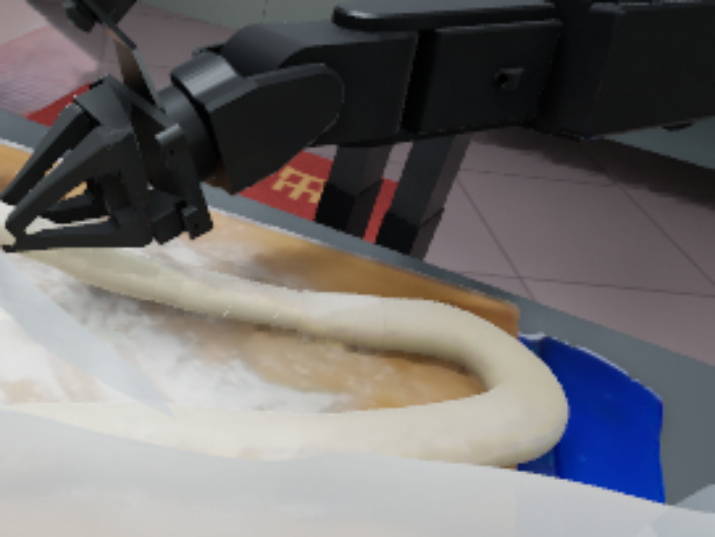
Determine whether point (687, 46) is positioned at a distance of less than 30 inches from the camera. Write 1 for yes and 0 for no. 1
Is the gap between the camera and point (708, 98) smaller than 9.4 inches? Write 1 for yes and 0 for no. 0
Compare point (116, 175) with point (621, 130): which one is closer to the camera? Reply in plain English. Point (116, 175) sits closer.
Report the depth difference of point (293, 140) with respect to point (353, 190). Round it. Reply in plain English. -24 inches, approximately.
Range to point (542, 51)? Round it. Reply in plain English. Estimated at 20 inches.
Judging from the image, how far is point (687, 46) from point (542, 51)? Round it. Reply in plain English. It comes to 4 inches.
